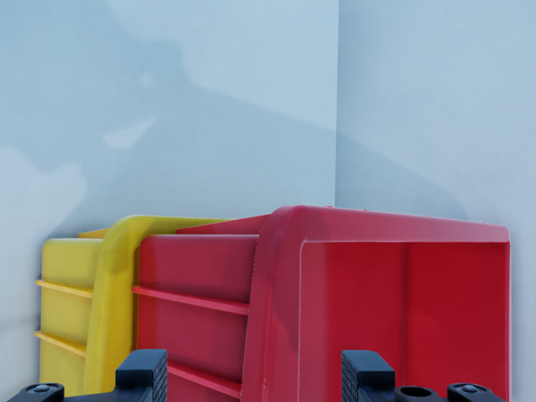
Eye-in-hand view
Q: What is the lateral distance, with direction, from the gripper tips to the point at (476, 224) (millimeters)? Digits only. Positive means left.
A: -116
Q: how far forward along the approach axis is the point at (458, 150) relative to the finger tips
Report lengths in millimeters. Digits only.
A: 245
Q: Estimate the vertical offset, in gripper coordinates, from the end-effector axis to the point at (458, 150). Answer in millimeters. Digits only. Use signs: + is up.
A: 94
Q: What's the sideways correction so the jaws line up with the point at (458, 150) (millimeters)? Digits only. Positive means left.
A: -150
